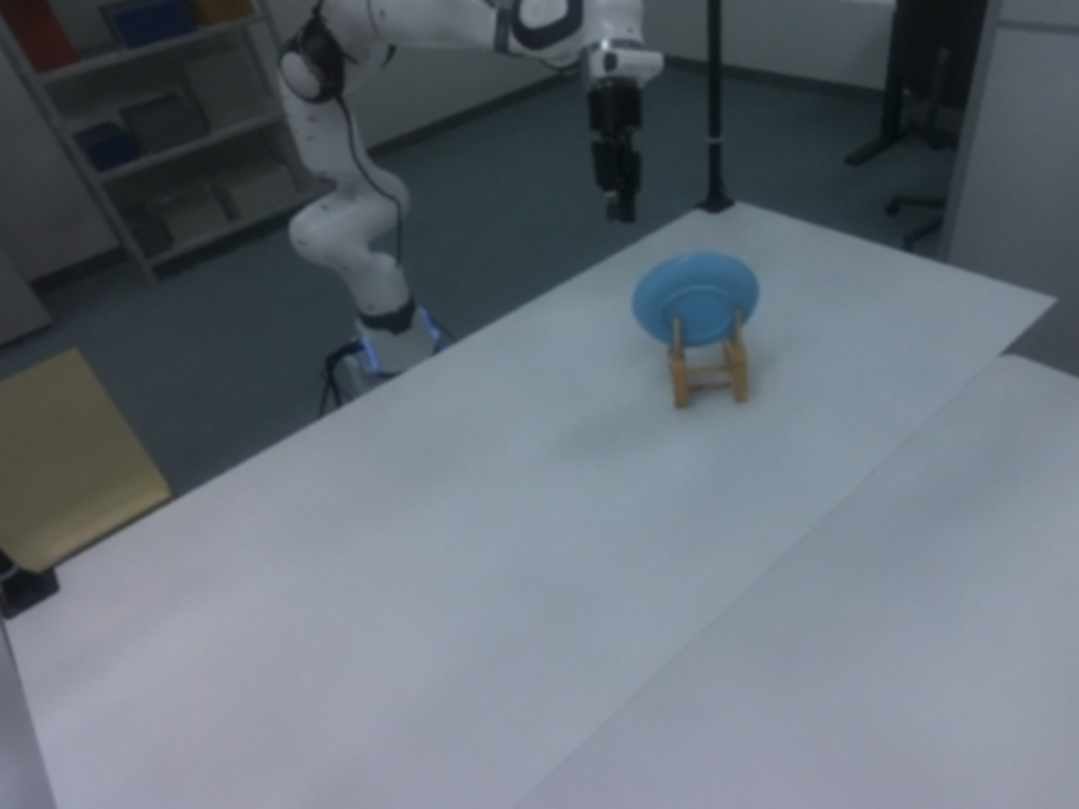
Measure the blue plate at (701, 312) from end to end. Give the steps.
Physical span ≈ 19.6 cm
Edge pixels: (630, 300), (759, 300)
Span in pixels = 759 - 630 = 129 px
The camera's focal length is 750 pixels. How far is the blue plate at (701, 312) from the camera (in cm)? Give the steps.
Distance from the camera = focal length * physical span / span in pixels = 750 * 19.6 / 129 = 114.0 cm
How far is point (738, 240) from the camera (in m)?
1.65
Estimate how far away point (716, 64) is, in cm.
158.4
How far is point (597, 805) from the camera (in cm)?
78.0
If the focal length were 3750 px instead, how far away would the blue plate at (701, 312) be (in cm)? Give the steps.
Distance from the camera = focal length * physical span / span in pixels = 3750 * 19.6 / 129 = 569.8 cm
